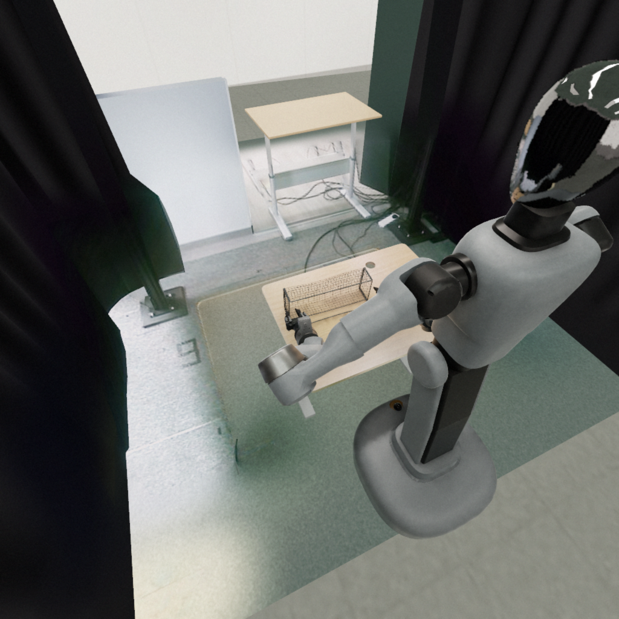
the depth at the spot at x=437, y=496? Report lengths in feet.
4.4
what depth is the black wire mesh basket located at x=285, y=293 at
Report lengths in feet.
4.4
How far is the spot at x=471, y=318 from me, looking through this camera? Report lengths in feet.
2.4
Please determine how far apart the spot at x=471, y=318 and the black wire mesh basket located at x=285, y=293 are. Report lengths in feet.
2.5
Compare the spot at x=442, y=418 with the spot at x=282, y=364: which one is closer to the camera?
spot at x=282, y=364
